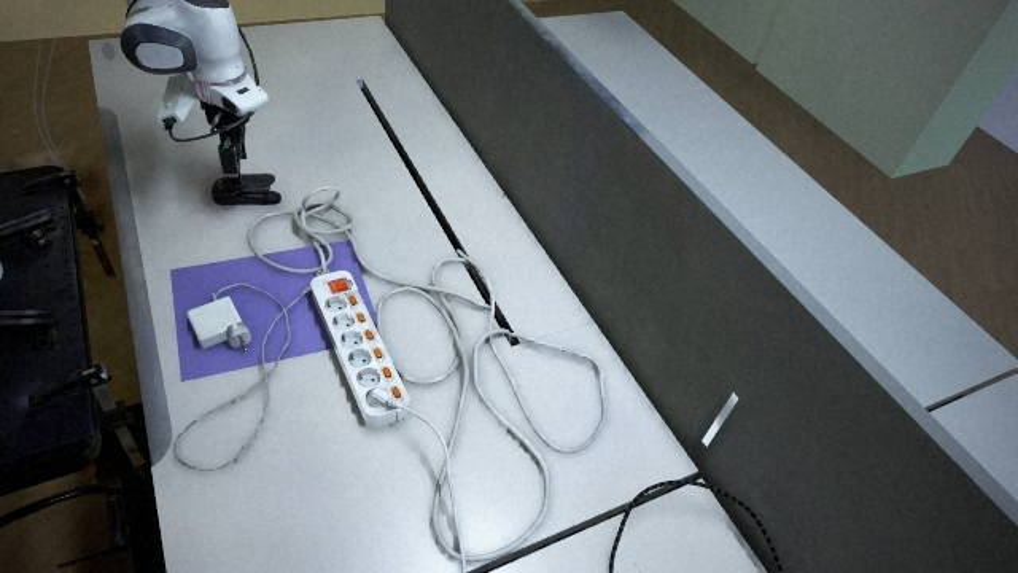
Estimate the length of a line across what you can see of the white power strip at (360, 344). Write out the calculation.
Actual size ≈ 7.7 cm
Opposite edges: (337, 355), (380, 336)
Apparent size = √((380 − 337)² + (355 − 336)²) = 47 px
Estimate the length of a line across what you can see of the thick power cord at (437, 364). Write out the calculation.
Actual size ≈ 10.8 cm
Opposite edges: (407, 380), (464, 351)
Apparent size = √((464 − 407)² + (380 − 351)²) = 64 px
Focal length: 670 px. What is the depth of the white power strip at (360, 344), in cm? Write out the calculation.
Depth = focal length × actual size / apparent size = 670 × 7.7 / 47 = 109.8 cm
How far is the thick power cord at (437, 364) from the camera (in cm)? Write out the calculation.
Depth = focal length × actual size / apparent size = 670 × 10.8 / 64 = 113.1 cm
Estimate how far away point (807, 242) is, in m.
1.532
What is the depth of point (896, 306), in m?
1.423
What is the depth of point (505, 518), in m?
0.992
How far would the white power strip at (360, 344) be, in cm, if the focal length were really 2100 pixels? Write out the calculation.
Depth = focal length × actual size / apparent size = 2100 × 7.7 / 47 = 344.0 cm
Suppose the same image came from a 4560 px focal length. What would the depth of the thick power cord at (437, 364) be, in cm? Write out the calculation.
Depth = focal length × actual size / apparent size = 4560 × 10.8 / 64 = 769.5 cm
